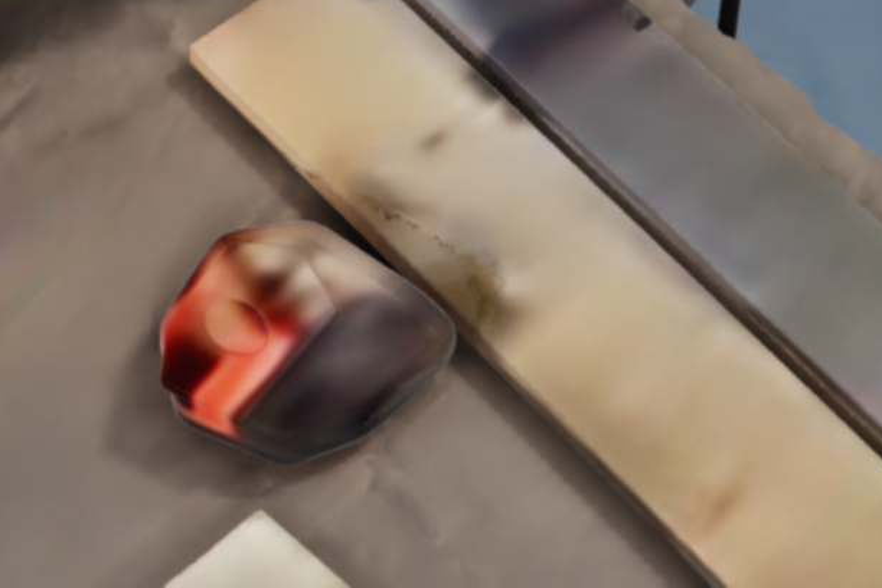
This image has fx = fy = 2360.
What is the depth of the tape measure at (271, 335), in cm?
80.9
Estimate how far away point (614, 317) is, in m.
0.830
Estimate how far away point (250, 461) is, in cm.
80.3
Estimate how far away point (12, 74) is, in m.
0.881
